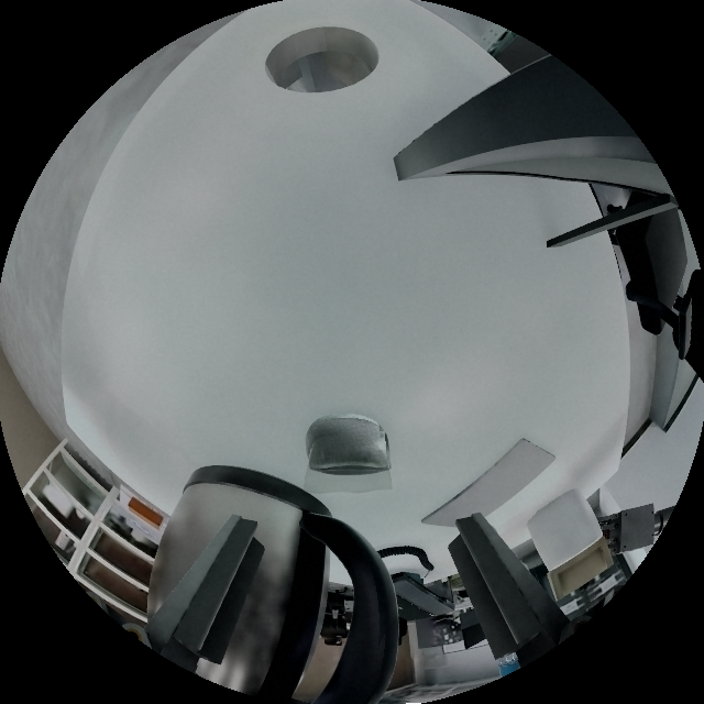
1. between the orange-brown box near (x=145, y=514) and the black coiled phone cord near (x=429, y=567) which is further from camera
The orange-brown box, I'd say.
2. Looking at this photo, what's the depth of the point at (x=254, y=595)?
It's about 3.5 inches away.
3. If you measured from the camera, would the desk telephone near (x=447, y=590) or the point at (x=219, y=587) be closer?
The point at (x=219, y=587), I think.
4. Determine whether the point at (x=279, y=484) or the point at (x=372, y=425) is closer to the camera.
The point at (x=372, y=425), it seems.
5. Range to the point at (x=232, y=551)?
Roughly 2.4 inches from the viewpoint.
